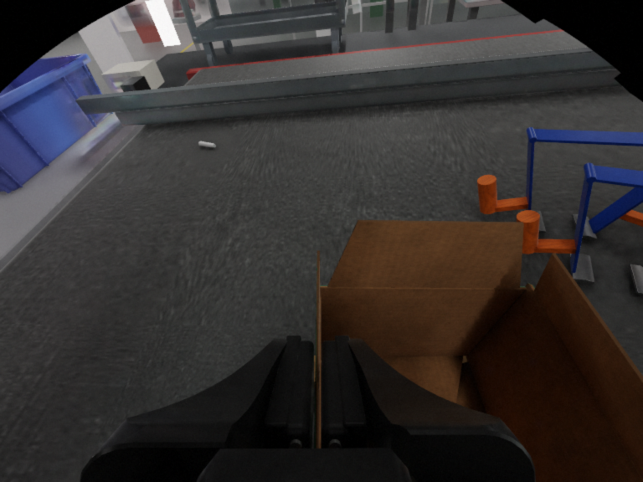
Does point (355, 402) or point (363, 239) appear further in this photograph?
point (363, 239)

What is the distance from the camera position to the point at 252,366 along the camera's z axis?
8.9cm

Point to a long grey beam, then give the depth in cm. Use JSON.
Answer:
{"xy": [550, 60], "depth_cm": 62.3}

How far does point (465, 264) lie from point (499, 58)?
0.681 metres

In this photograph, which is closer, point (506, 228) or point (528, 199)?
point (506, 228)

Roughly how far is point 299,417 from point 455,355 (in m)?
0.246

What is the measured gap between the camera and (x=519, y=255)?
0.564 feet

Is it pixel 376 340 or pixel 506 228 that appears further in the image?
pixel 376 340

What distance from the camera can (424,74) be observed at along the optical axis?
661mm

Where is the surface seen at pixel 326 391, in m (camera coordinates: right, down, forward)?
(0.001, 0.044, 0.085)

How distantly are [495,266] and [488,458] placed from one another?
0.153 m

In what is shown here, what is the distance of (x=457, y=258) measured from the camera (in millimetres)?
173

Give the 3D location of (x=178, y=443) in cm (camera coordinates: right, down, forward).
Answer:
(-2.3, 3.2, 4.6)

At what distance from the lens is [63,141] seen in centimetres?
89.4

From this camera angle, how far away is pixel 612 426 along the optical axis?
13.8 centimetres

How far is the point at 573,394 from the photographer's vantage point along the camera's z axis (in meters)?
0.160

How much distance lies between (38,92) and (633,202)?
4.294 ft

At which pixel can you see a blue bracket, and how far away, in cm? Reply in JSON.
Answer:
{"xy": [578, 261], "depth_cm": 35.8}

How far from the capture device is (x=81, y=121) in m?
0.953
